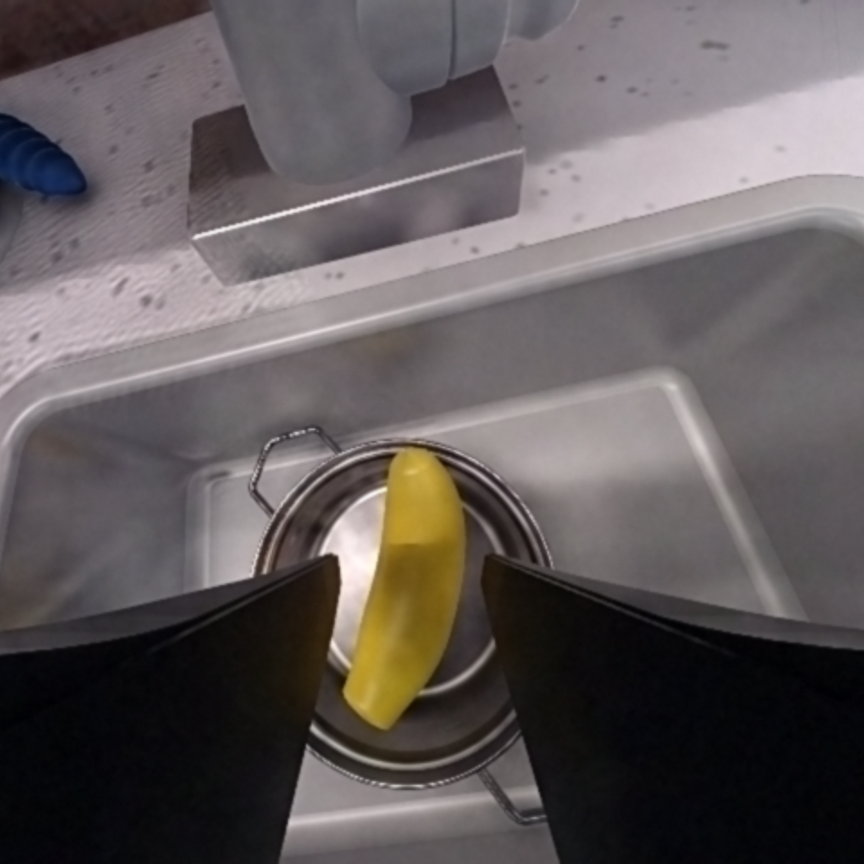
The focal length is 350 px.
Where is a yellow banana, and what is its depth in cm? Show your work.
Position in the image: (391, 670)
Opposite edges: (383, 728), (439, 460)
Span in pixels = √((439 − 383)² + (728 − 460)²) = 274 px
Real span ≈ 7.9 cm
Distance = focal length × real span / span in pixels = 350 × 7.9 / 274 = 10.1 cm
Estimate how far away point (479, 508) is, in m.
0.140
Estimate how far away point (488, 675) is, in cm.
12.1
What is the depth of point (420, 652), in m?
0.104
